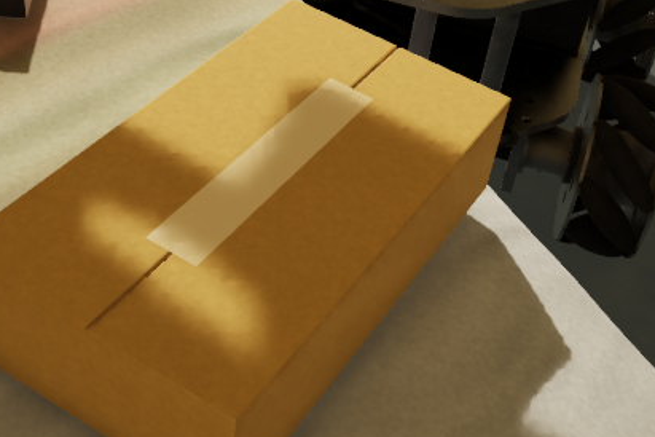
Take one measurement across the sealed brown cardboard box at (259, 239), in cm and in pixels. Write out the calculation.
True size ≈ 12.7 cm
Endpoints: (116, 126), (374, 330)
Size in pixels = √((374 - 116)² + (330 - 126)²) = 329 px
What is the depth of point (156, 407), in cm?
33.6
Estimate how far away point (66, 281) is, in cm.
34.6
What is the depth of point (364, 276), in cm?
37.4
